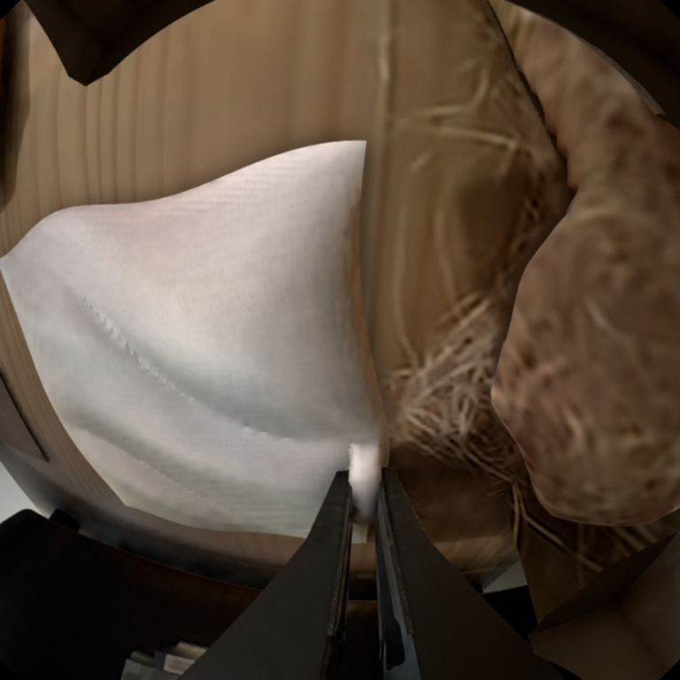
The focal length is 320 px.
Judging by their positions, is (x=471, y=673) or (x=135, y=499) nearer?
(x=471, y=673)

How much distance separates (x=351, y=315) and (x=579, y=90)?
6.3 centimetres

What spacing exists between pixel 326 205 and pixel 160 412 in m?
0.07

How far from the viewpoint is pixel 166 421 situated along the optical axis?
0.282ft

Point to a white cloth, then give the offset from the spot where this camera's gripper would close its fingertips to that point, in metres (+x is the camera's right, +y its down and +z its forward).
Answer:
[193, 382], offset (-0.046, -0.034, -0.018)

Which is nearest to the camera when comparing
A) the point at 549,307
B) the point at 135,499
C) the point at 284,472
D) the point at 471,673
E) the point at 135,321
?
the point at 471,673

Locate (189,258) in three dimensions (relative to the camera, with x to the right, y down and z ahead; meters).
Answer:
(-0.033, -0.018, 0.063)

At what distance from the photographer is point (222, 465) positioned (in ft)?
0.30

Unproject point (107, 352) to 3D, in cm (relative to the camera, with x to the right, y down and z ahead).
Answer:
(-6.7, 0.4, 7.6)

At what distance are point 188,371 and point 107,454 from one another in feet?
0.24

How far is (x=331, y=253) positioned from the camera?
0.207ft

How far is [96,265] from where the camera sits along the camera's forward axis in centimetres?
6.4

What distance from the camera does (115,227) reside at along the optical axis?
61 millimetres

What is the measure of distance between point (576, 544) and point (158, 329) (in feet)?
0.42

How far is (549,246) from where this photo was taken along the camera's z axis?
5.0 cm

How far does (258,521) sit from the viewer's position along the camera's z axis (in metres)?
0.11

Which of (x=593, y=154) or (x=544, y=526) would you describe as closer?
(x=593, y=154)

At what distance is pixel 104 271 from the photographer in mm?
65
